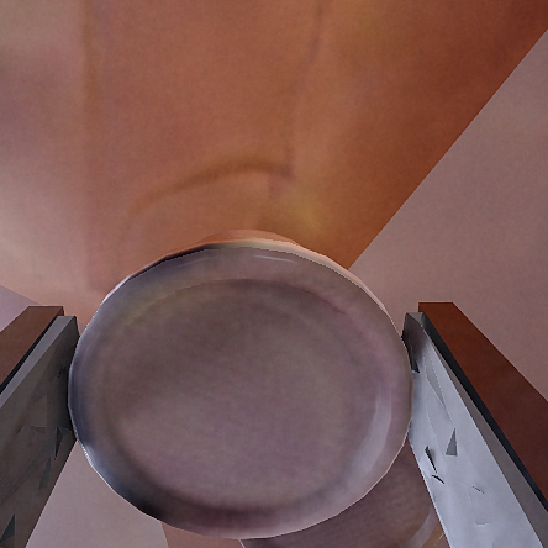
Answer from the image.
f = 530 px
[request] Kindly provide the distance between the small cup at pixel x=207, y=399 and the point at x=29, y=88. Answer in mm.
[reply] I get 66 mm.
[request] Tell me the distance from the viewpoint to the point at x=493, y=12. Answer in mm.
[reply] That's 90 mm.
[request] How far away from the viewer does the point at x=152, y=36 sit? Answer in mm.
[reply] It's 90 mm away.
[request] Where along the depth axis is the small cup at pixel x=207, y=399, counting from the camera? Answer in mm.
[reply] 64 mm from the camera.
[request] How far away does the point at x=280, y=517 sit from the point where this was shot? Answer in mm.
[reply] That's 70 mm.
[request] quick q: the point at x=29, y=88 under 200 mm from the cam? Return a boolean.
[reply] True
